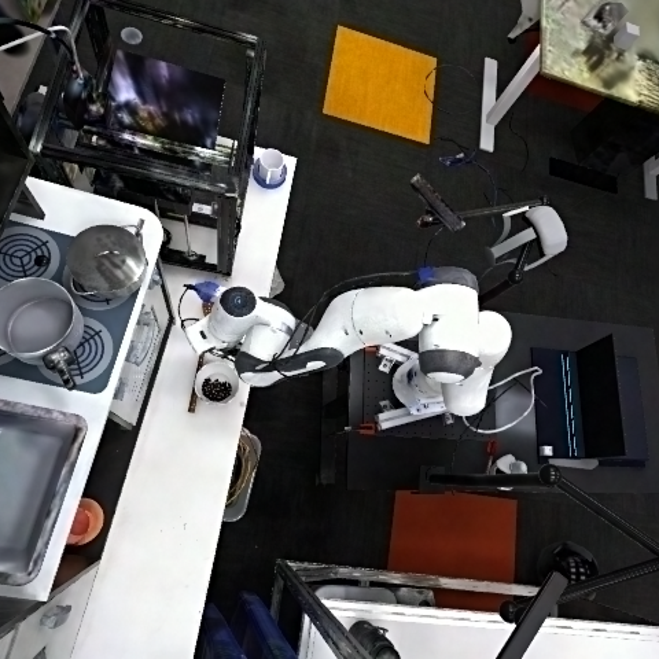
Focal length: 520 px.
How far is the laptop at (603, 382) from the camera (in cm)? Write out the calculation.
True size ≈ 36.8 cm
Endpoints: (599, 339), (610, 459)
Apparent size = √((610 - 599)² + (459 - 339)²) = 121 px
Depth = focal length · true size / apparent size = 520 · 36.8 / 121 = 158.1 cm
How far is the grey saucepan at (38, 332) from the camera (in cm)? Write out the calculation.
True size ≈ 12.6 cm
Endpoints: (22, 360), (65, 289)
Apparent size = √((65 - 22)² + (360 - 289)²) = 83 px
Depth = focal length · true size / apparent size = 520 · 12.6 / 83 = 78.9 cm
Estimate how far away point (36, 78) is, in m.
2.419
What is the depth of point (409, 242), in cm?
272.0
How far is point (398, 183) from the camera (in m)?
2.799
